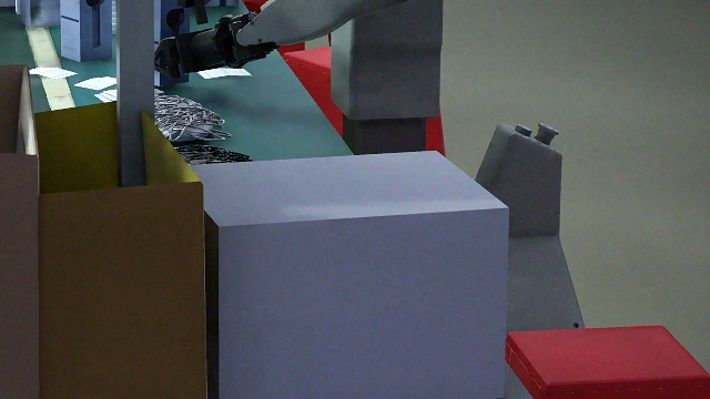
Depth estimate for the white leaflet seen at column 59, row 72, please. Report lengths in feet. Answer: about 14.7 ft
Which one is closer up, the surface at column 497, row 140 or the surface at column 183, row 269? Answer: the surface at column 183, row 269
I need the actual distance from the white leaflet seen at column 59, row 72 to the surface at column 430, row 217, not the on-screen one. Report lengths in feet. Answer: about 5.8 ft
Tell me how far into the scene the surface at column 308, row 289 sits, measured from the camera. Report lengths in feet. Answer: about 9.2 ft
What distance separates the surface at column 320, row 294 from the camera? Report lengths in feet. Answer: about 9.3 ft
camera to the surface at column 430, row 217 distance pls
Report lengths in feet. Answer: about 9.3 ft
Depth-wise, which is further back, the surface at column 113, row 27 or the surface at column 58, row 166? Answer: the surface at column 113, row 27
